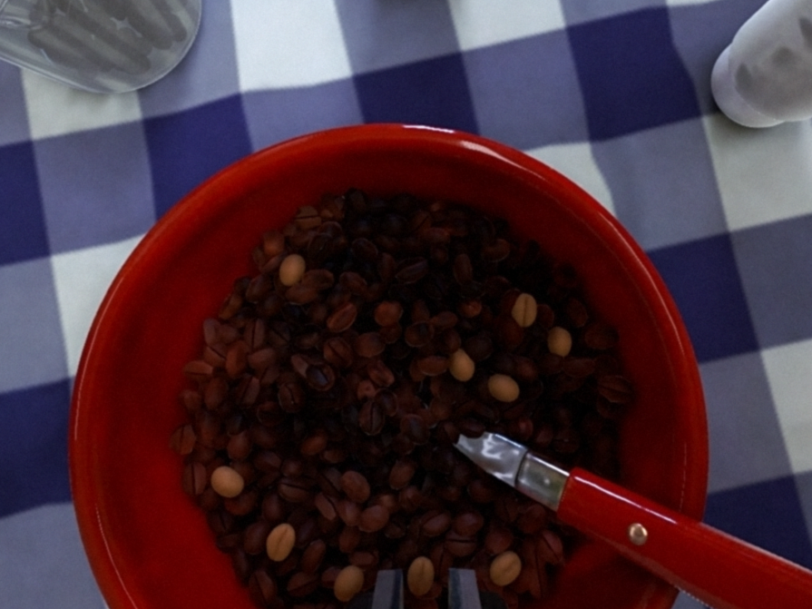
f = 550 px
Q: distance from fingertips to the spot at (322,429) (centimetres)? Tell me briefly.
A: Distance from the fingertips to the spot at (322,429): 5.5 cm.
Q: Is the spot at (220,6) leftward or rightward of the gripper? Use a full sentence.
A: With respect to the fingers, the spot at (220,6) is located on the left.
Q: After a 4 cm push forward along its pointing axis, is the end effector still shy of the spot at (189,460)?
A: No.
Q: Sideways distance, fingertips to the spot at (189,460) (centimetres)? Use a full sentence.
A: Lining my fingers up with the spot at (189,460) takes a sideways move of 7.3 cm left.
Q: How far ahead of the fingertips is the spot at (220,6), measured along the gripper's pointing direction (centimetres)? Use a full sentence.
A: The along-axis distance from the fingertips to the spot at (220,6) works out to 4.6 cm.
